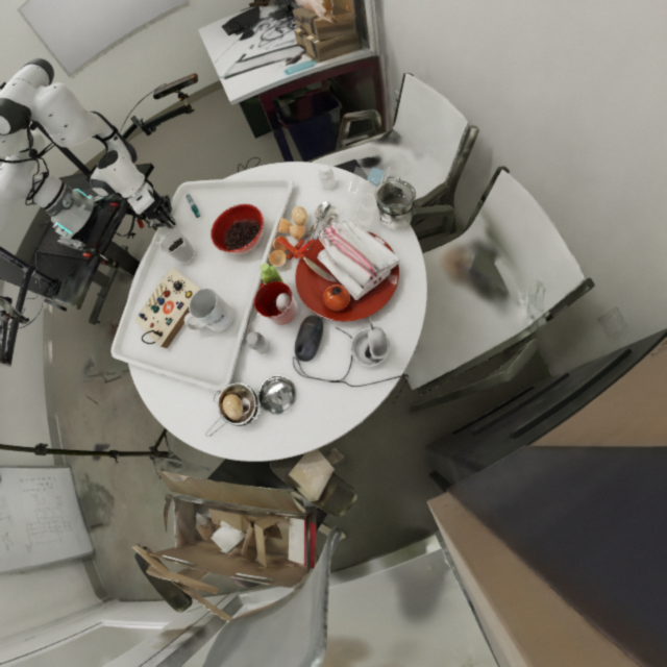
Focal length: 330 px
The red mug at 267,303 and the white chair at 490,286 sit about 74.1cm from each other.
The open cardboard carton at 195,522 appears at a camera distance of 91.6cm.
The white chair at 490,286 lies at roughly 102.6cm from the camera.
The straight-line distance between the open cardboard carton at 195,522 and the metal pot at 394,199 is 118.4cm.
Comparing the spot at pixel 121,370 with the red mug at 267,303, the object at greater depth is the spot at pixel 121,370.
